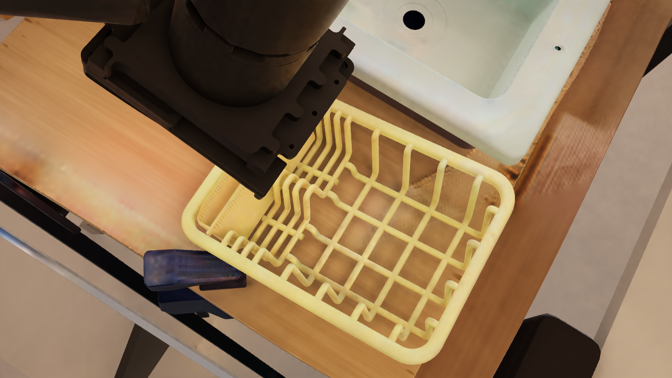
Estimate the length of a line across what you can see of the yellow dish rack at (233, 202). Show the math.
Physical span: about 13.1 cm
Opposite edges: (299, 304), (392, 124)
Span in pixels = sqrt((392 - 299)^2 + (304 - 124)^2) = 203 px
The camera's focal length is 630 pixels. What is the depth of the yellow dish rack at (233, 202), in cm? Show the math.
Distance from the camera = focal length * physical span / span in pixels = 630 * 13.1 / 203 = 40.7 cm
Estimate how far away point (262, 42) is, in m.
0.21
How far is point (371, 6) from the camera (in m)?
0.47
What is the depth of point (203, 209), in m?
0.41
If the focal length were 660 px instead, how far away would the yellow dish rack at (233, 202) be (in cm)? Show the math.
Distance from the camera = focal length * physical span / span in pixels = 660 * 13.1 / 203 = 42.6 cm
